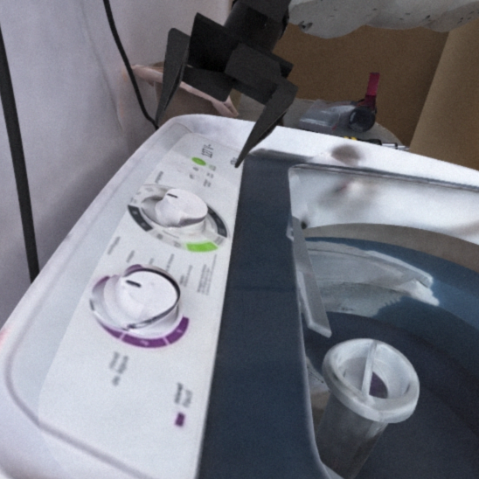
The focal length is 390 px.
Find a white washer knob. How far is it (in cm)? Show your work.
Pixel: (176, 214)
Edge pixels: (160, 201), (206, 223)
Apparent size = √((206 - 160)² + (223 - 201)²) = 51 px
Physical size ≈ 5.3 cm
Depth = focal length · physical size / apparent size = 390 · 5.3 / 51 = 40.5 cm
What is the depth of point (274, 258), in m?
0.393
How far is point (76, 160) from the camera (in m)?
0.485
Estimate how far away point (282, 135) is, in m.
0.608
